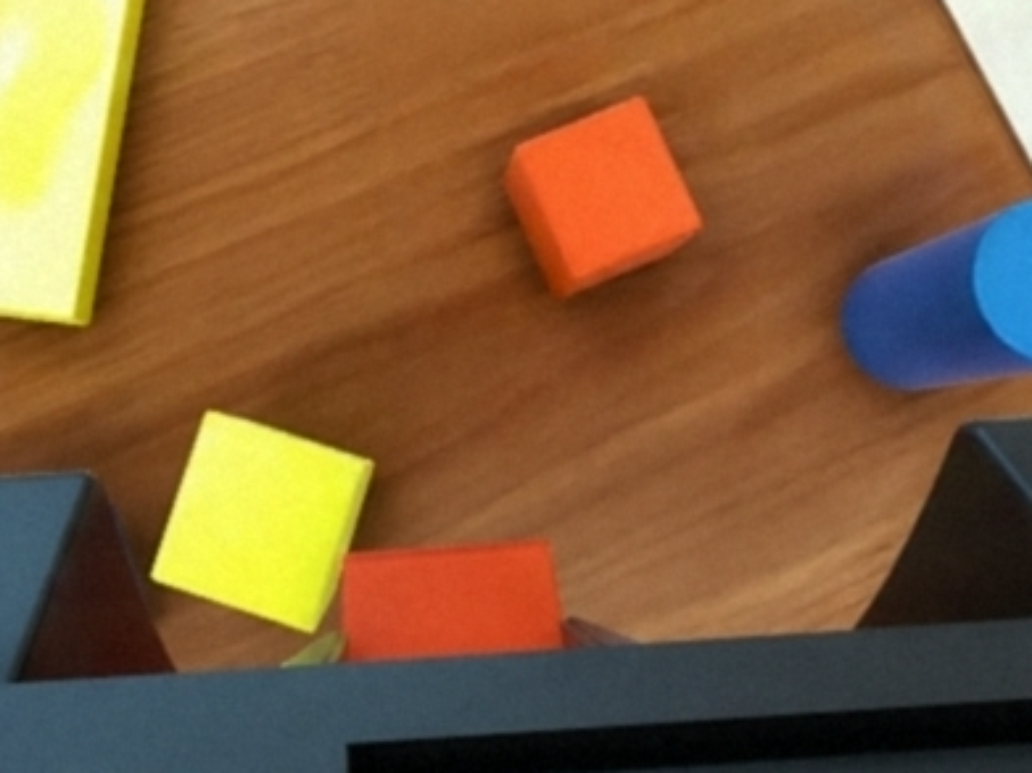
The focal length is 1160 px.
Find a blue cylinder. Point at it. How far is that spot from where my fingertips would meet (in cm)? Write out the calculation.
Where the fingertips would meet: at (444, 652), depth ≈ 15.4 cm
Blue cylinder: at (969, 312), depth ≈ 20.2 cm
Ahead = object depth - fingertip depth = 20.2 - 15.4 = 4.8 cm
Right of the fingertips ≈ 9.2 cm
Down from the fingertips ≈ -4.3 cm
Straight-line distance = √(ahead² + right² + down²) = √(4.8² + 9.2² + (-4.3)²) = 11.2 cm
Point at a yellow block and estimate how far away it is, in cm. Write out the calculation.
Position in the image: (230, 547)
Edges: (235, 606), (292, 435)
Span in the image = √((292 - 235)² + (606 - 435)²) = 180 px
Actual span ≈ 2.9 cm
Depth = focal length × actual span / span in the image = 1160 × 2.9 / 180 = 18.7 cm
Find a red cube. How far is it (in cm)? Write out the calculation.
Position in the image: (624, 172)
Edges: (568, 124), (631, 268)
Span in the image = √((631 - 568)² + (268 - 124)²) = 157 px
Actual span ≈ 3.3 cm
Depth = focal length × actual span / span in the image = 1160 × 3.3 / 157 = 24.4 cm
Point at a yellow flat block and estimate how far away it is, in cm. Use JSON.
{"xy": [51, 228], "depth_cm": 24.5}
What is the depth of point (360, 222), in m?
0.261
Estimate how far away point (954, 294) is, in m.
0.206
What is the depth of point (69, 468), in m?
0.251
